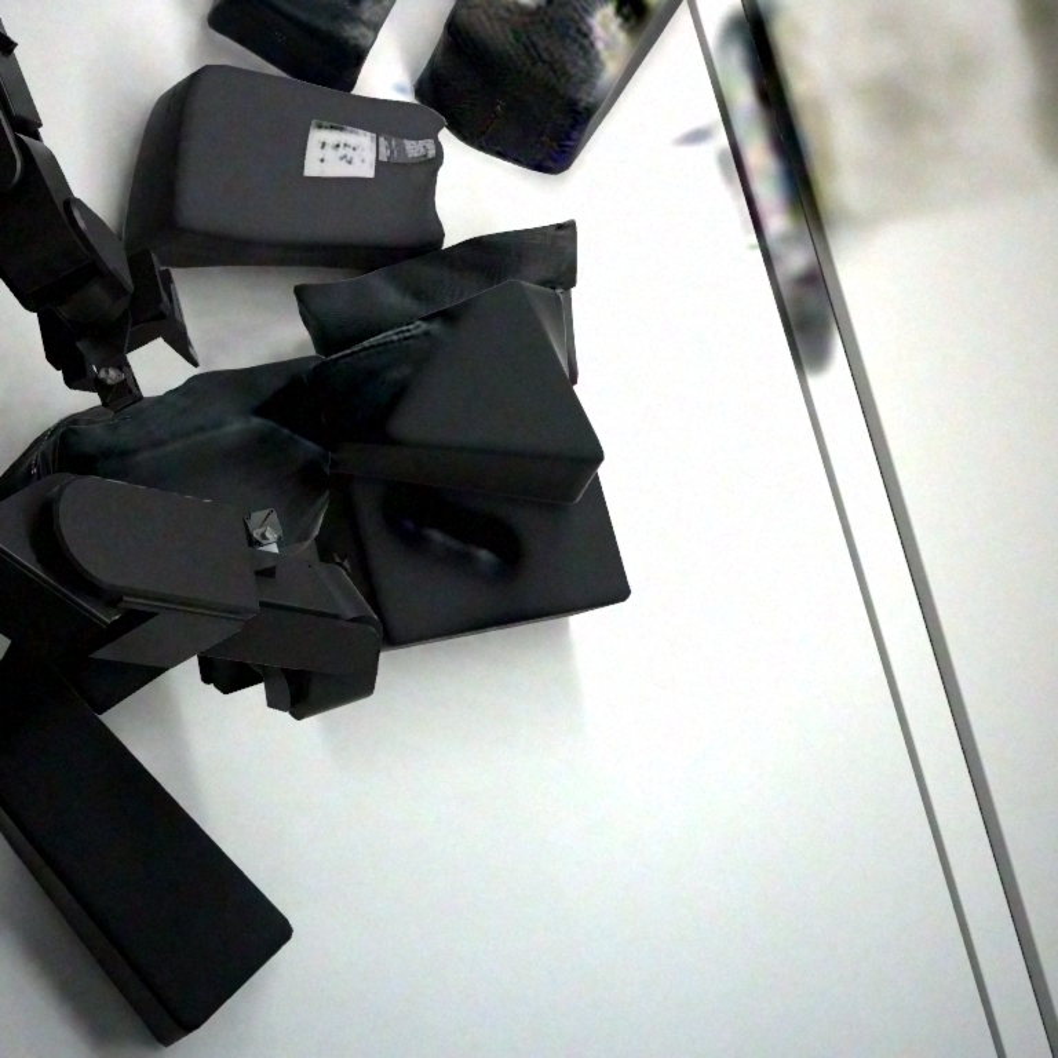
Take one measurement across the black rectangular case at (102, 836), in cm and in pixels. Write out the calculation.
Physical size: about 13.0 cm
Opposite edges: (44, 891), (160, 783)
Apparent size = sqrt((160 - 44)^2 + (891 - 783)^2) = 158 px
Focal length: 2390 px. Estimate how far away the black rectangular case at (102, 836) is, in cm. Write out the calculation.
Distance from the camera = focal length * physical size / apparent size = 2390 * 13.0 / 158 = 196.6 cm
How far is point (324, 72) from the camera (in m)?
2.105
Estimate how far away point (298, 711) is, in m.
1.755
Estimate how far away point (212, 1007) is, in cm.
188.8
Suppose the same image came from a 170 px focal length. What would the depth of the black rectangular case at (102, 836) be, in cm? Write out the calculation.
Distance from the camera = focal length * physical size / apparent size = 170 * 13.0 / 158 = 14.0 cm
